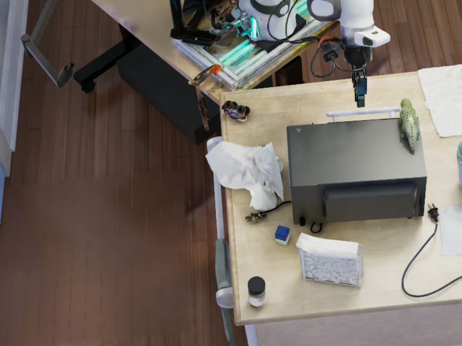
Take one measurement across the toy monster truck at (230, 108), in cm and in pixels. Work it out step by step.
Actual size: about 7.5 cm
Endpoints: (222, 105), (245, 114)
Size in pixels = sqrt((245 - 222)^2 + (114 - 105)^2) = 25 px
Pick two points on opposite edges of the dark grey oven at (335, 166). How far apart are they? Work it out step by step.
Actual size: about 35.9 cm
Endpoints: (288, 170), (424, 161)
Size in pixels = sqrt((424 - 288)^2 + (170 - 161)^2) = 136 px
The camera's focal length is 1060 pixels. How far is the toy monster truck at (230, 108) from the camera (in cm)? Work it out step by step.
Depth = focal length * actual size / size in pixels = 1060 * 7.5 / 25 = 318.0 cm
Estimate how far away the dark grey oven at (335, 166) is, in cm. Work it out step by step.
Depth = focal length * actual size / size in pixels = 1060 * 35.9 / 136 = 279.8 cm
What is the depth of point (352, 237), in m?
2.930
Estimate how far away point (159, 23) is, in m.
3.549
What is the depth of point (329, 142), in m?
2.869
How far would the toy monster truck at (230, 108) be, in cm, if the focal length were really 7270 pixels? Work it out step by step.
Depth = focal length * actual size / size in pixels = 7270 * 7.5 / 25 = 2181.0 cm
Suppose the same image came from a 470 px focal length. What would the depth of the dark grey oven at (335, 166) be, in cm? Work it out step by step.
Depth = focal length * actual size / size in pixels = 470 * 35.9 / 136 = 124.1 cm
